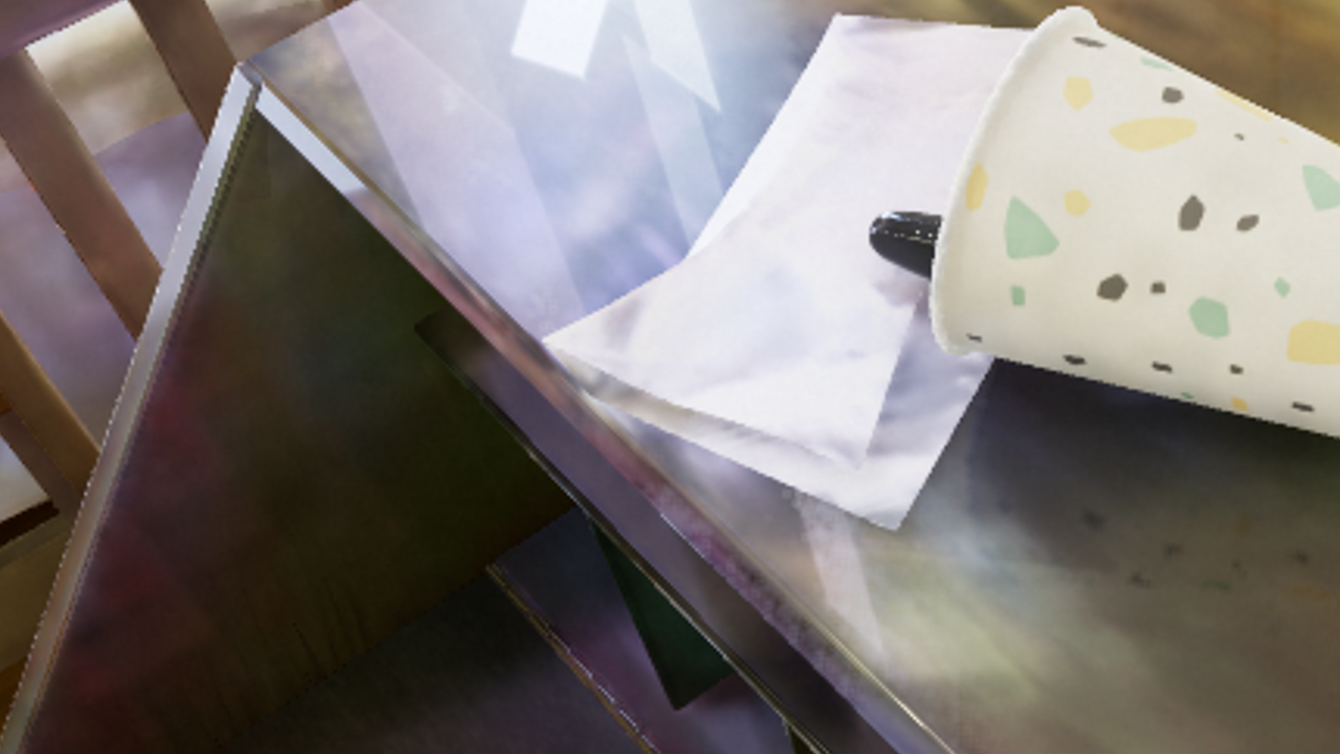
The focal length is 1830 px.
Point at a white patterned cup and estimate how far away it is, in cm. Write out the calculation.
Location: (1282, 322)
Opposite edges: (1130, 388), (1269, 112)
Size in pixels = sqrt((1269 - 1130)^2 + (388 - 112)^2) = 309 px
Actual size ≈ 7.0 cm
Distance = focal length * actual size / size in pixels = 1830 * 7.0 / 309 = 41.5 cm
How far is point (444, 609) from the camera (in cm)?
78.7
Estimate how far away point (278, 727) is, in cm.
75.9
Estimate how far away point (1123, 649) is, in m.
0.42
